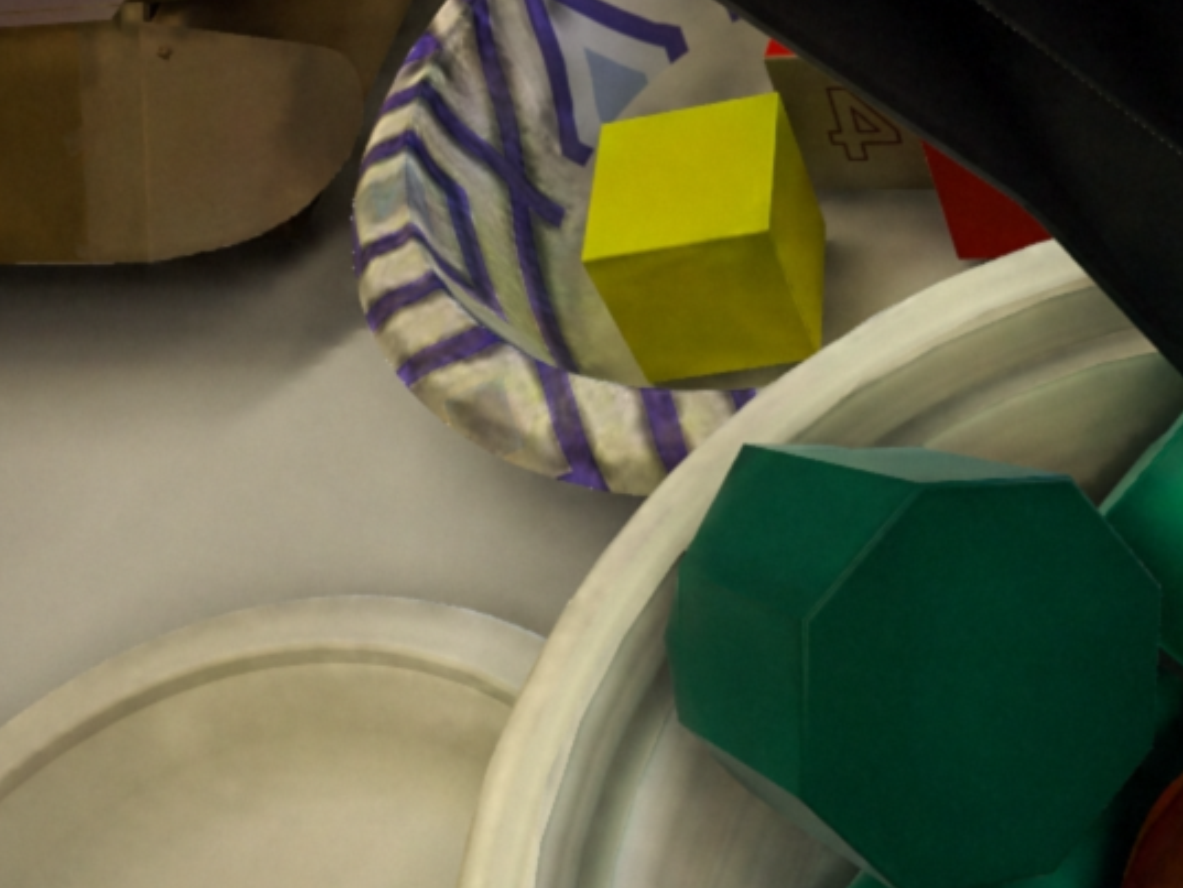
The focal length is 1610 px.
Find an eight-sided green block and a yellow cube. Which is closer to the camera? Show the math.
Eight-sided green block: pixel (1005, 622), depth ≈ 14.7 cm
Yellow cube: pixel (721, 217), depth ≈ 23.2 cm
Compare the depths: 14.7 < 23.2
Answer: eight-sided green block
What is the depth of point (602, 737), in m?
0.166
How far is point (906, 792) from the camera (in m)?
0.145
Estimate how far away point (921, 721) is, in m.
0.145
